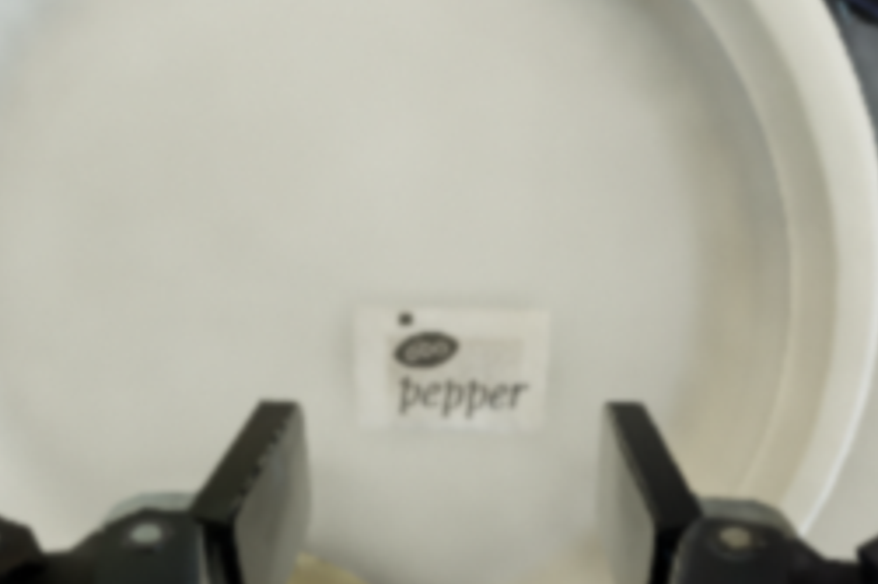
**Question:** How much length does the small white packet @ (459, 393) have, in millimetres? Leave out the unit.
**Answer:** 38

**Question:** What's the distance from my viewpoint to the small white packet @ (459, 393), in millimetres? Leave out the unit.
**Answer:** 151

